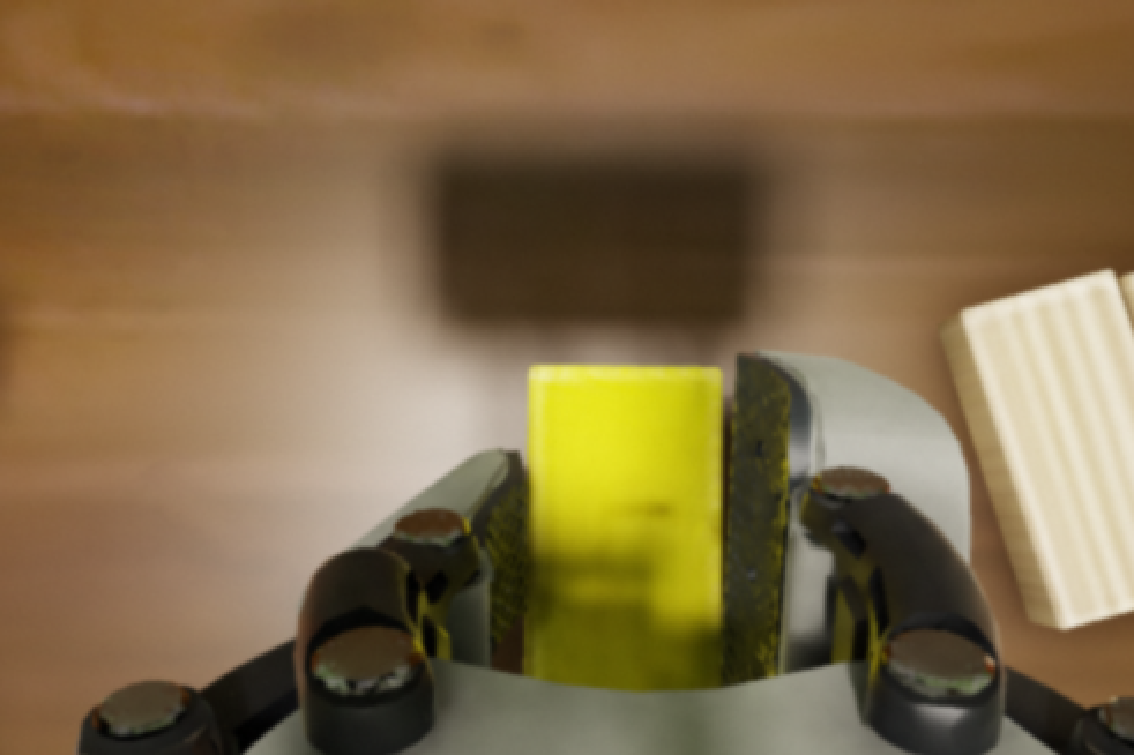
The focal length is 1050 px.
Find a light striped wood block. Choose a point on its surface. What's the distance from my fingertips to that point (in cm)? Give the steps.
Where the fingertips would meet: pixel (622, 487), depth ≈ 16.5 cm
Light striped wood block: pixel (1072, 456), depth ≈ 18.6 cm
Forward = object depth - fingertip depth = 18.6 - 16.5 = 2.1 cm
Right of the fingertips ≈ 8.1 cm
Down from the fingertips ≈ -0.4 cm
Distance = sqrt(forward^2 + right^2 + down^2) = sqrt(2.1^2 + 8.1^2 + (-0.4)^2) = 8.4 cm
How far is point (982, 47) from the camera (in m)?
0.21
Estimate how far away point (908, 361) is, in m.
0.20
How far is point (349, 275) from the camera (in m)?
0.20
